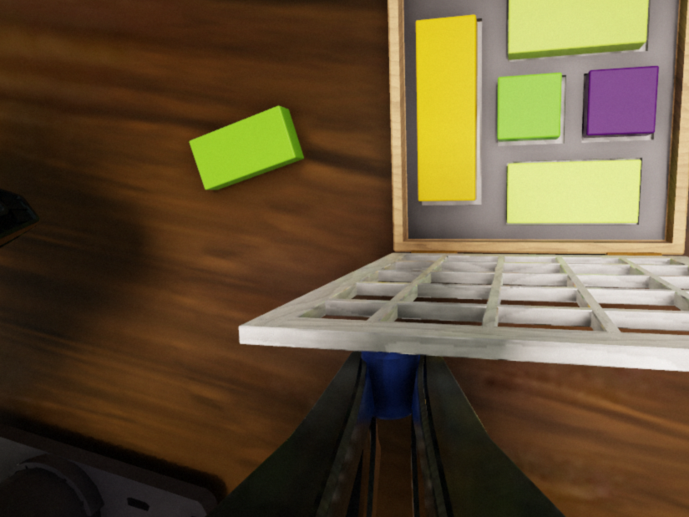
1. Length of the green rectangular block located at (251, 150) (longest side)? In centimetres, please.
5.7 centimeters, roughly.
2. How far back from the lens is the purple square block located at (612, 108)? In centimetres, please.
19.4 centimeters or so.
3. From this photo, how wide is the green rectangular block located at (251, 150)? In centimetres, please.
My estimate is 2.8 centimeters.
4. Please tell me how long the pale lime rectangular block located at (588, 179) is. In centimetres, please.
Roughly 5.6 centimeters at its longest.
